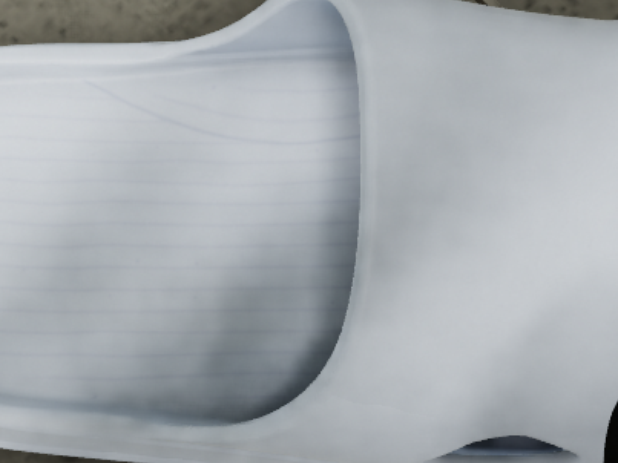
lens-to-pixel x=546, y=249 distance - 6.7in.
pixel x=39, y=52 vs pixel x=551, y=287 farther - Pixel x=39, y=52.
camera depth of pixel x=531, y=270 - 6.7in.
